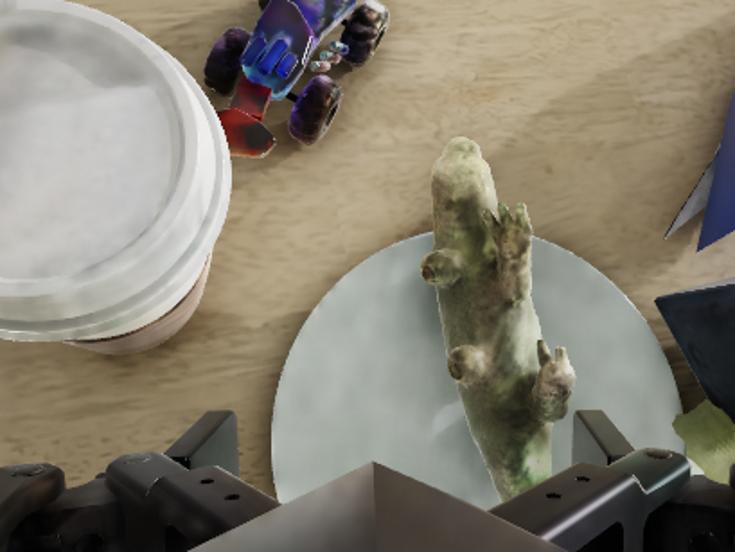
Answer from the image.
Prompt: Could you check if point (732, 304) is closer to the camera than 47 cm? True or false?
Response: true

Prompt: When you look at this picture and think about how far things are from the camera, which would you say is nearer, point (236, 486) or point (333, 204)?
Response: point (236, 486)

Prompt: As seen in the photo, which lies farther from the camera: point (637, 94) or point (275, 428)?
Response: point (637, 94)

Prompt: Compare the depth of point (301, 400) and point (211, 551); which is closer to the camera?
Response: point (211, 551)

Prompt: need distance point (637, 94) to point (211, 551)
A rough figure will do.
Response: 35 cm

